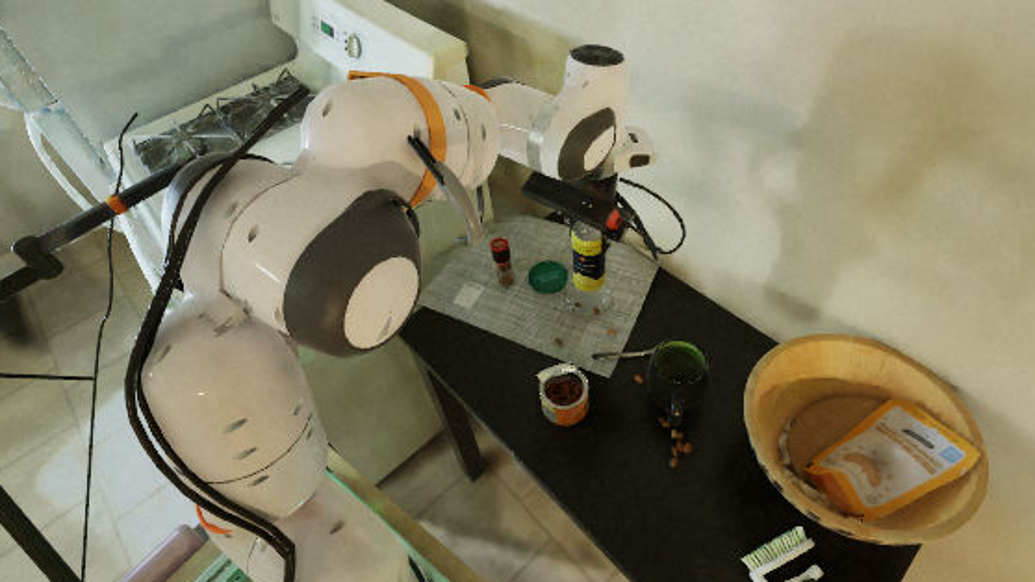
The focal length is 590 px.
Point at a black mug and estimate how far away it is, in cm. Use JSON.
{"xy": [674, 360], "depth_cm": 106.4}
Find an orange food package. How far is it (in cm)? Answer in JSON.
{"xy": [894, 449], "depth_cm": 84.1}
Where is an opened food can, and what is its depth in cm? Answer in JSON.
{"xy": [562, 412], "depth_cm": 99.7}
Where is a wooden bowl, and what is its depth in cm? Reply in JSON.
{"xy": [796, 386], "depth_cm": 96.9}
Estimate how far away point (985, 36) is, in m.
0.608
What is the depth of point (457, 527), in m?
1.638
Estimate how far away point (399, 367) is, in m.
1.507
